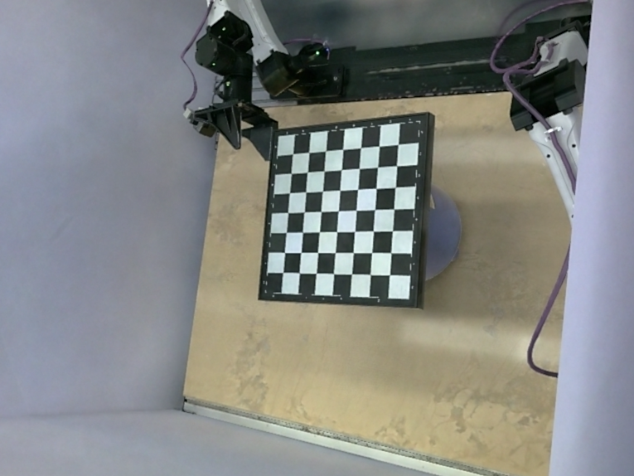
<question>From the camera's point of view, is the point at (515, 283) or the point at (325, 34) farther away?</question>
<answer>point at (325, 34)</answer>
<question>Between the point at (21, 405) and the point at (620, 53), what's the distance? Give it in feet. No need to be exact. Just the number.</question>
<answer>4</answer>
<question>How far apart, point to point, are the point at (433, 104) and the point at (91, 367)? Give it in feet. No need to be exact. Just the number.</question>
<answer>3</answer>
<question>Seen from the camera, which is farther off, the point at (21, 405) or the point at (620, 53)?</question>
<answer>point at (21, 405)</answer>
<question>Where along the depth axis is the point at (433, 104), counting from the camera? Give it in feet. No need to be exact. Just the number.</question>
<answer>5</answer>
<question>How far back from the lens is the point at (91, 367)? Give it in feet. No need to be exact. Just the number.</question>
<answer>6</answer>
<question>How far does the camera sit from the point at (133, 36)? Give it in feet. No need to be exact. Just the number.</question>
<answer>6</answer>
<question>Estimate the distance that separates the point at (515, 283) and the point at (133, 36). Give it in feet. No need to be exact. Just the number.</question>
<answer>3</answer>
